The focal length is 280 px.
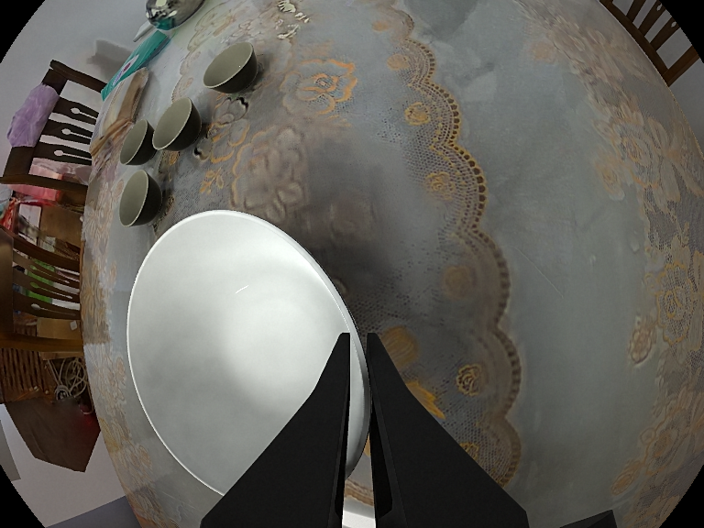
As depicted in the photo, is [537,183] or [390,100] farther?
[390,100]

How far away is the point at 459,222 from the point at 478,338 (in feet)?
0.239

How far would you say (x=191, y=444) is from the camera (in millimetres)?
109

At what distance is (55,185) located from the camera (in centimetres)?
44.2

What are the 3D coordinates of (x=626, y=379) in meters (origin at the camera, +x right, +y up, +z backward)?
(0.193, -0.081, -0.116)

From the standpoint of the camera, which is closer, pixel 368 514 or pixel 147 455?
pixel 368 514

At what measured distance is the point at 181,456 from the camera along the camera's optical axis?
0.328ft

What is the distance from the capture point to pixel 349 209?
0.186m

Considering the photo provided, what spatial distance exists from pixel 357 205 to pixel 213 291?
107mm

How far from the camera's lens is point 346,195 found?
188mm

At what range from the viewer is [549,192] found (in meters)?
0.149

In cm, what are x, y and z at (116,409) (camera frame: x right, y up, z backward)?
(-32.8, -20.2, -25.3)

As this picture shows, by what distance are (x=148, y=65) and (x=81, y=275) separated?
0.413 meters

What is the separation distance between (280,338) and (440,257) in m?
0.107

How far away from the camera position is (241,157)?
22.0cm

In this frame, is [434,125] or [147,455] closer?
[434,125]

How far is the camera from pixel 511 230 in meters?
0.155
